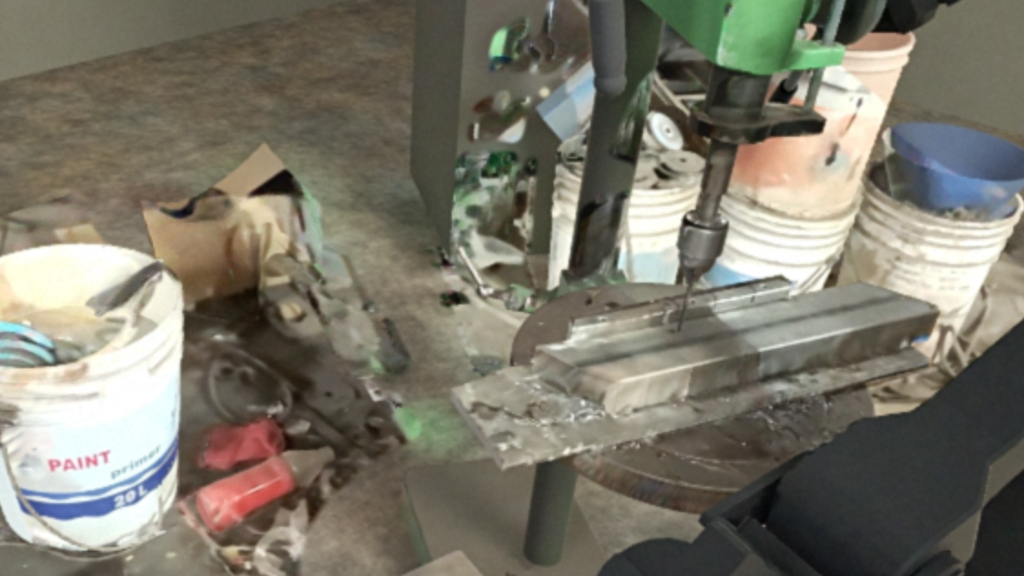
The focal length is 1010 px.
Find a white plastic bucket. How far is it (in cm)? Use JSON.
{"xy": [28, 389], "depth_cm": 135.4}
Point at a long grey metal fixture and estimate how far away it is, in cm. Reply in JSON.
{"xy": [604, 360], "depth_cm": 93.7}
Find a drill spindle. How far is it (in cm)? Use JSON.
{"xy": [746, 110], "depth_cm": 82.3}
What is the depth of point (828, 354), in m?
1.019
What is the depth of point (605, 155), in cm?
114.7
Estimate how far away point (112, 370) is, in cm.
138.7
